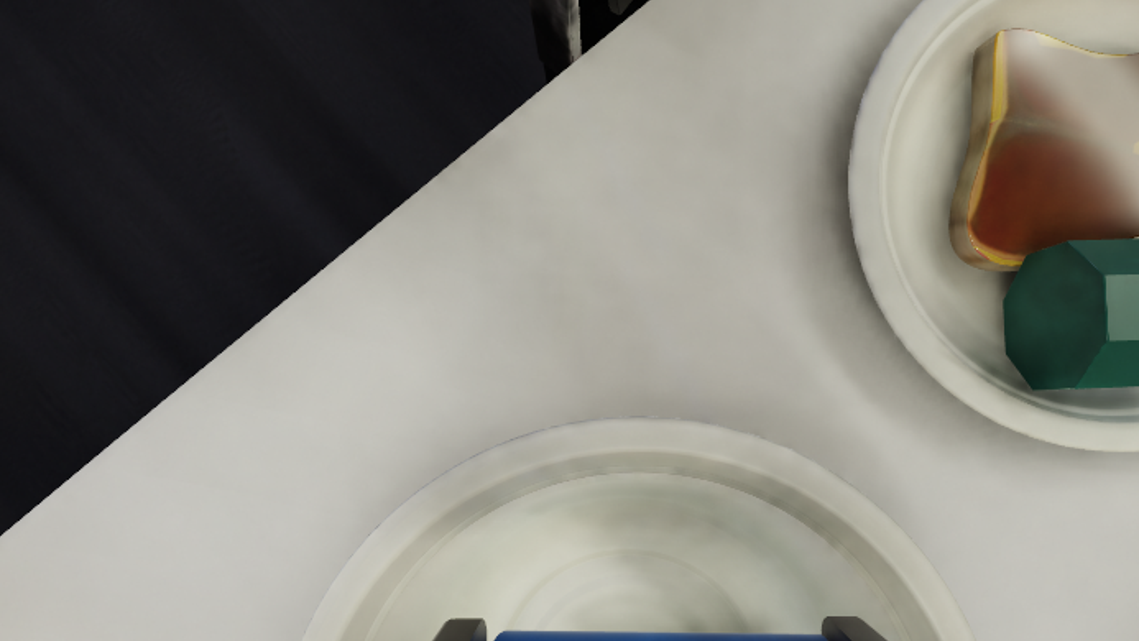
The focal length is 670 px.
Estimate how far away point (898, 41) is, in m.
0.186
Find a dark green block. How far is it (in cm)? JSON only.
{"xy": [1105, 316], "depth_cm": 15.9}
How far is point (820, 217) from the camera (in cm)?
20.3
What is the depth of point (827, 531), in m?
0.149
